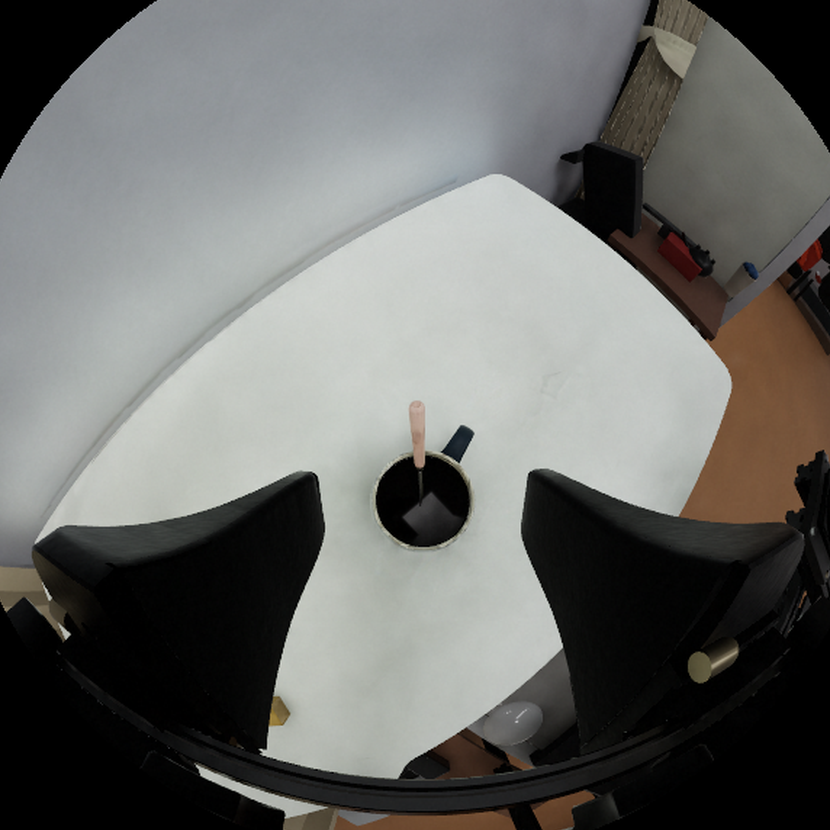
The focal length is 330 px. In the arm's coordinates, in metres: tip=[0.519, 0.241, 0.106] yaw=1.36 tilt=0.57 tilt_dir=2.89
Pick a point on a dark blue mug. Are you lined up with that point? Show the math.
Dark blue mug: pixel (407, 521)
Going straight down, the gripper lands at: (416, 508)
Gap right in the picture ≈ -0.008 m
Gap up in the picture ≈ -0.012 m
Picture right, in the arm's axes = (cos(yaw), sin(yaw)) = (cos(1.36), sin(1.36)) = (0.209, 0.978)
Picture up, in the arm's axes = (-sin(yaw), cos(yaw)) = (-0.978, 0.209)
Move = gap right × picture right + gap up × picture up = -0.008 × (0.209, 0.978) + (-0.012) × (-0.978, 0.209) = (0.010, -0.010) m
Target = tip + move = (0.519, 0.241) + (0.010, -0.010) = (0.529, 0.231) m
Distance to move = √(0.010² + (-0.010)²) = 0.014 m
Lined up (within 0.02 m)? 0.014 < 0.02, so yes
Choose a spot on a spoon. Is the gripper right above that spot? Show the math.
Spoon: pixel (418, 436)
Going straight down, the gripper lands at: (416, 508)
Gap right in the picture ≈ 0.001 m
Gap up in the picture ≈ 0.048 m
Picture right, in the arm's axes = (cos(yaw), sin(yaw)) = (cos(1.36), sin(1.36)) = (0.209, 0.978)
Picture up, in the arm's axes = (-sin(yaw), cos(yaw)) = (-0.978, 0.209)
Move = gap right × picture right + gap up × picture up = 0.001 × (0.209, 0.978) + 0.048 × (-0.978, 0.209) = (-0.047, 0.011) m
Target = tip + move = (0.519, 0.241) + (-0.047, 0.011) = (0.472, 0.252) m
Distance to move = √((-0.047)² + 0.011²) = 0.048 m
Lined up (within 0.02 m)? 0.048 ≥ 0.02, so no
